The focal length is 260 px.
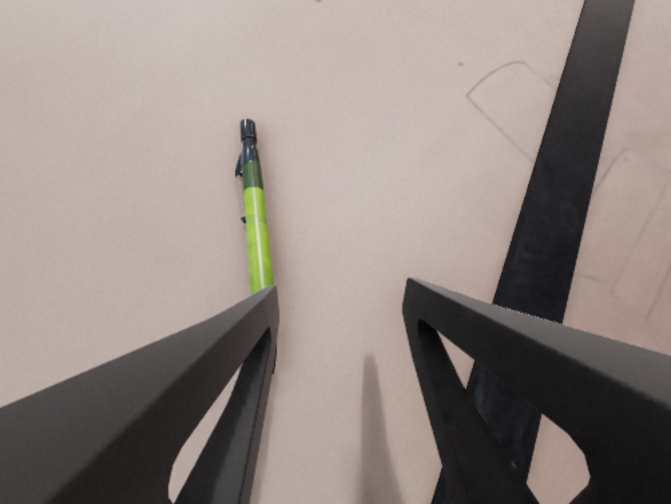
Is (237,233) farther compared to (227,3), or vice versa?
(227,3)

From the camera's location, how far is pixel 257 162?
0.495 ft

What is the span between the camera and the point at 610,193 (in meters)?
0.156

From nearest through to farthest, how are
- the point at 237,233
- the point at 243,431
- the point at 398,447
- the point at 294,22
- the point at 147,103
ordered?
the point at 243,431
the point at 398,447
the point at 237,233
the point at 147,103
the point at 294,22

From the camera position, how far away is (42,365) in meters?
0.121

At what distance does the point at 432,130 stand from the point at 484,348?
15.8 centimetres

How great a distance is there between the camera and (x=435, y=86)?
0.600 ft

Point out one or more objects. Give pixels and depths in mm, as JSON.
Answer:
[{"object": "green mechanical pencil", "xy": [246, 182], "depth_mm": 144}, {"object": "long black ruler", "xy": [582, 123], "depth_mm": 170}]

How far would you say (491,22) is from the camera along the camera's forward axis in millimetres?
204

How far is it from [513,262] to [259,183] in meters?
0.142

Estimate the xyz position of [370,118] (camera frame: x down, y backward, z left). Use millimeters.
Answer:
(-87, -174, -21)

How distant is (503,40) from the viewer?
0.197 metres

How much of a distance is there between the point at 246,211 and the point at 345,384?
10.1 cm

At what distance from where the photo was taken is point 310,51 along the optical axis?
0.636 feet

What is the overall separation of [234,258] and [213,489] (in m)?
0.104

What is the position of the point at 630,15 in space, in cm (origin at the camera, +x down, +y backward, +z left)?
(-16.7, -20.2, -20.7)

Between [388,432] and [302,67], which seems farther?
[302,67]

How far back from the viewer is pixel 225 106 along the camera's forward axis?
177 millimetres
